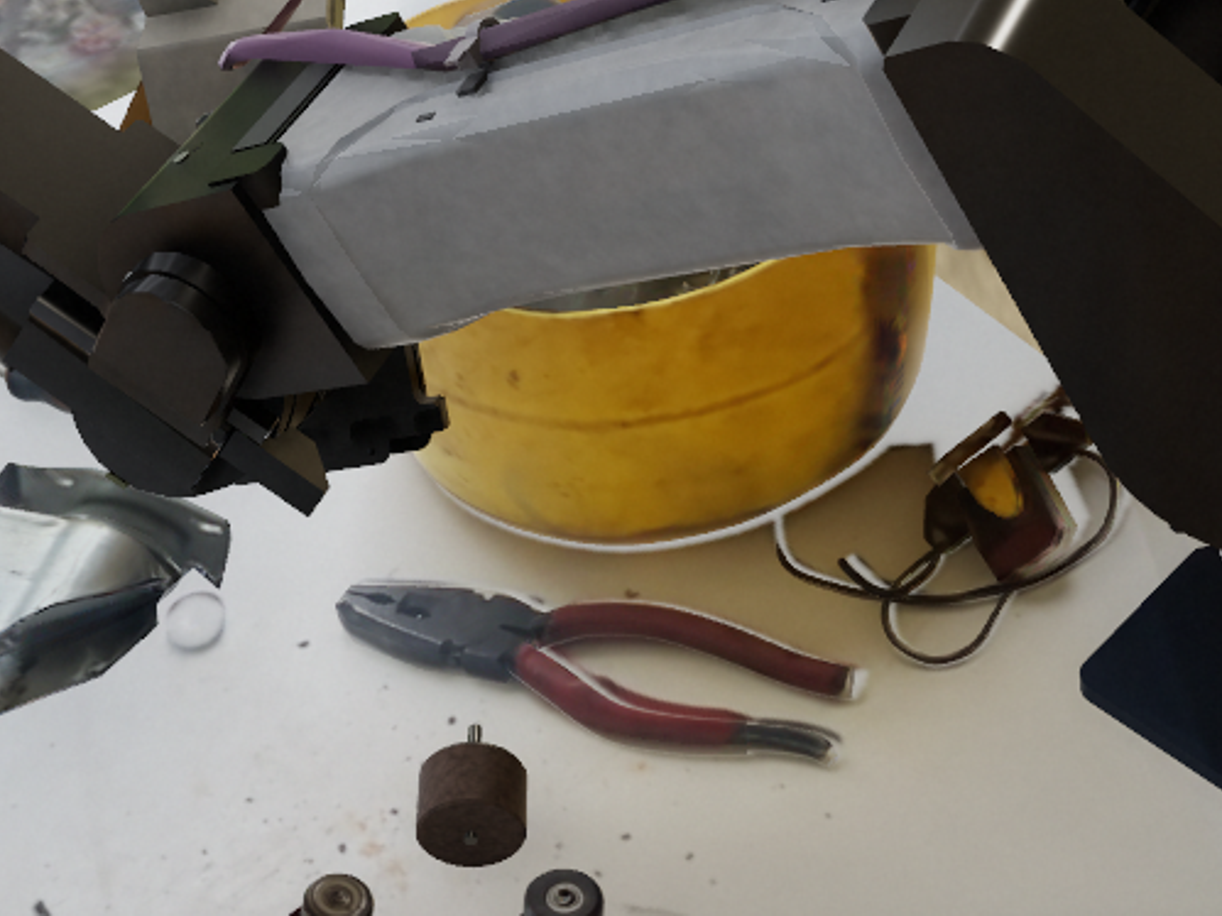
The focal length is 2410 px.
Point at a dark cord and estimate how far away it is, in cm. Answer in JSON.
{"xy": [865, 591], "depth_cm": 88.4}
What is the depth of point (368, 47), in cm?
54.1
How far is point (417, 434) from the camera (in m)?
0.724
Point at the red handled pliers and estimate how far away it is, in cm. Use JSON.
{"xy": [471, 638], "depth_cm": 87.5}
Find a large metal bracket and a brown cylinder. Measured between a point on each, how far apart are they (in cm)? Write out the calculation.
Large metal bracket: pixel (104, 579), depth ≈ 84.4 cm
Brown cylinder: pixel (491, 819), depth ≈ 79.6 cm
Offset in the image plane ≈ 15.5 cm
Depth offset = 84.4 − 79.6 = 4.8 cm
Straight-line distance = √(offset in the image plane² + depth offset²) = √(15.5² + 4.8²) = 16.2 cm
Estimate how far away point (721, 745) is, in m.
0.830
